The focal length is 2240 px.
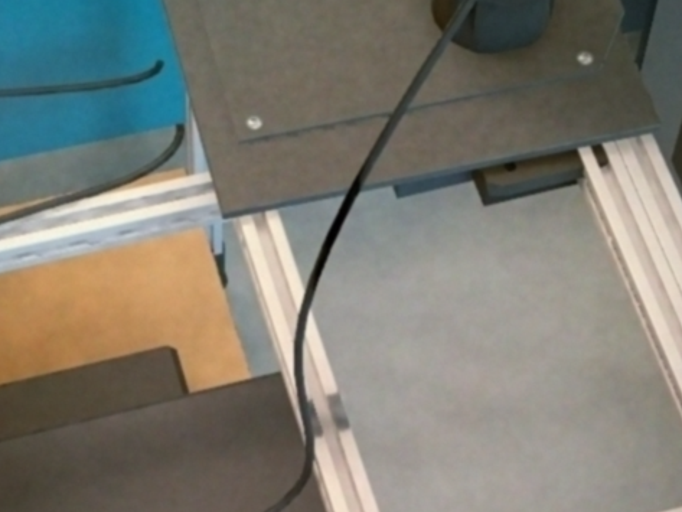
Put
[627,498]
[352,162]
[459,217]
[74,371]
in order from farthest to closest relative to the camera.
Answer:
1. [459,217]
2. [627,498]
3. [74,371]
4. [352,162]

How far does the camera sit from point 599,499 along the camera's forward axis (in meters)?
1.685

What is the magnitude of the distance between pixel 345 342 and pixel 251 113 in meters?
0.653

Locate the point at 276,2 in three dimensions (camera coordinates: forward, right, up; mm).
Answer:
(1152, -33, 131)

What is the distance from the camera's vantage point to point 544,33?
1.146 metres

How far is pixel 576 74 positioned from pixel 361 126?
11.4cm

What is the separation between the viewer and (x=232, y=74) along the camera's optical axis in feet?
3.695

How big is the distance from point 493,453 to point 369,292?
17.0cm

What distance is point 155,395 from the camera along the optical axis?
1481 millimetres

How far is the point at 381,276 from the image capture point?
1.784 m

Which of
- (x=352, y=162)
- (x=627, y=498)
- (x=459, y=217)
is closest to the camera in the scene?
(x=352, y=162)

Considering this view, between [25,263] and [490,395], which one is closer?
[25,263]

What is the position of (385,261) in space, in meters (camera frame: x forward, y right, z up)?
(1.791, 0.036, -0.005)

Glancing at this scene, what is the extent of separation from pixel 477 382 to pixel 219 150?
2.196 feet

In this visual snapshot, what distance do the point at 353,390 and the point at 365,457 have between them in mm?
59

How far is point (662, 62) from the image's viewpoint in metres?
1.680

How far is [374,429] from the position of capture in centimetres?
171.0

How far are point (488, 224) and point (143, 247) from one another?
0.346m

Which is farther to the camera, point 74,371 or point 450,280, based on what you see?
point 450,280

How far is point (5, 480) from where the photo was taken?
47.06 inches

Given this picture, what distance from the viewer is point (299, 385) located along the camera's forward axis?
976 mm

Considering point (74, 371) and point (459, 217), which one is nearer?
point (74, 371)

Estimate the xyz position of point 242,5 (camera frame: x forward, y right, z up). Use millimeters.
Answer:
(1151, -50, 129)
